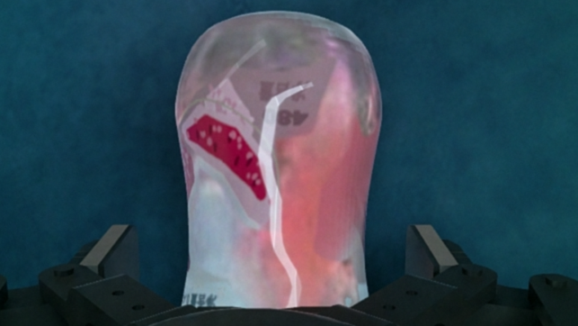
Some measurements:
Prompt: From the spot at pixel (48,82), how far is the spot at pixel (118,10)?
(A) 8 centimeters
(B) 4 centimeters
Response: B

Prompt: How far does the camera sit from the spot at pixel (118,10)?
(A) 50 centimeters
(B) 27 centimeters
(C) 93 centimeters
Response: B

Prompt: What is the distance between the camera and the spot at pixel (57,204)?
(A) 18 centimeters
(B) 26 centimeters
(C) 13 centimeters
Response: B

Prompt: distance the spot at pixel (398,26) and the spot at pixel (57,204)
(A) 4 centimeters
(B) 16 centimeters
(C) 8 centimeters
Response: B

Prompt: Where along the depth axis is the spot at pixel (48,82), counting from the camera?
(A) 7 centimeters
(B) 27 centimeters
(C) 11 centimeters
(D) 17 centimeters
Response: B

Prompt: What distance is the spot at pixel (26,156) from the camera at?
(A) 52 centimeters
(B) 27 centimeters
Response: B

